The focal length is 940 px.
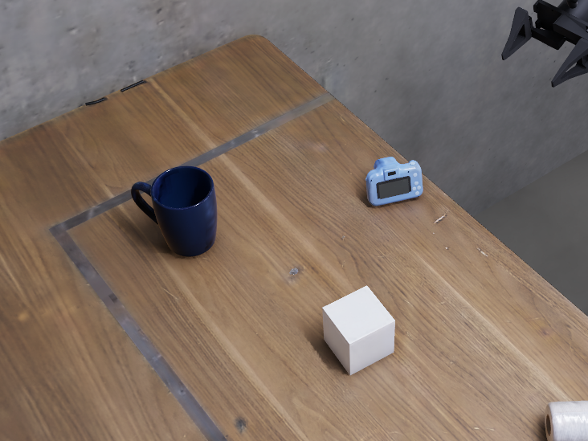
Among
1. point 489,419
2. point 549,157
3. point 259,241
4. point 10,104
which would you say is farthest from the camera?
point 549,157

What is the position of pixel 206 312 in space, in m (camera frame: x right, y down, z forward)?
(-0.112, 0.119, 1.251)

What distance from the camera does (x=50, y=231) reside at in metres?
1.365

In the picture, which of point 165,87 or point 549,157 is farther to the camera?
point 549,157

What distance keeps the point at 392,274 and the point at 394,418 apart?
0.719 feet

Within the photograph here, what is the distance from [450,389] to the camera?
3.769ft

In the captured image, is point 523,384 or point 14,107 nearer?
point 523,384

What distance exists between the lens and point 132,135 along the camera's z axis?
1497 mm

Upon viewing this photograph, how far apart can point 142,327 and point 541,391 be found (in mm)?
508

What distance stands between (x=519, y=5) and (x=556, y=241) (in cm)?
68.1

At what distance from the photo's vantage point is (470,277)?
126.5 cm

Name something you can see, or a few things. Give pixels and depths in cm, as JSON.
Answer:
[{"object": "white block", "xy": [359, 320], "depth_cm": 114.5}, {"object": "dark blue cup", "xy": [190, 234], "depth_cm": 126.9}, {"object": "white roll", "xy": [559, 418], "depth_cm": 105.6}]

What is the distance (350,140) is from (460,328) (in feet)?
1.263

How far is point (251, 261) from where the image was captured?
4.287ft

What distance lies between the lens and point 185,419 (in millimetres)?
1146

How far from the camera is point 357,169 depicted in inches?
55.82

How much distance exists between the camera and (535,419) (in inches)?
43.85

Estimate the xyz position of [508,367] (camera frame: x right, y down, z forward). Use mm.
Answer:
(266, 182, 1165)
